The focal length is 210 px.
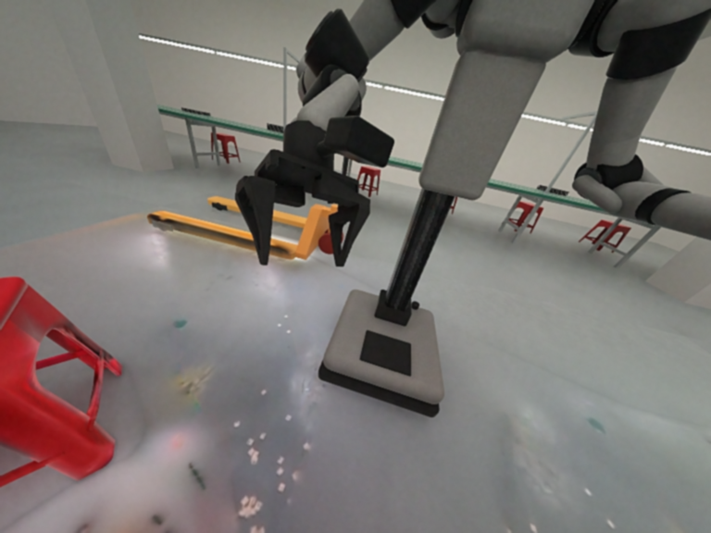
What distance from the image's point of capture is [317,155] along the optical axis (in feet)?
0.691

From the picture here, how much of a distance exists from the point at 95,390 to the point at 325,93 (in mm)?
997

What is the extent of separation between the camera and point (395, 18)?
37.3 centimetres

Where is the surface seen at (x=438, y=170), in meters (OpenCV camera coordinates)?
(0.213, -0.247, 0.531)

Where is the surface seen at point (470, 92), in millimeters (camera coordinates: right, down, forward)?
(250, -376, 447)

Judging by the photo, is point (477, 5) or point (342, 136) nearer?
point (342, 136)

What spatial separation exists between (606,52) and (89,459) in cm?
150.3

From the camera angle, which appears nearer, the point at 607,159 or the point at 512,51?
the point at 512,51

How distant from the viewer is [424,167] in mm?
546

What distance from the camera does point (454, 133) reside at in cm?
48.7

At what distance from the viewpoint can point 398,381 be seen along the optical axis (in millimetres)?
752

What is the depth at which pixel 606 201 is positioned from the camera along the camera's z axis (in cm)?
43.4

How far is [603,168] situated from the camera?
43.8 cm

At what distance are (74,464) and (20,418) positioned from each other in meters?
0.224

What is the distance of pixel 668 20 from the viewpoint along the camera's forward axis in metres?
0.298

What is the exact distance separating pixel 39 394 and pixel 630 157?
136.3 centimetres

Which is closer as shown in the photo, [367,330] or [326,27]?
[326,27]
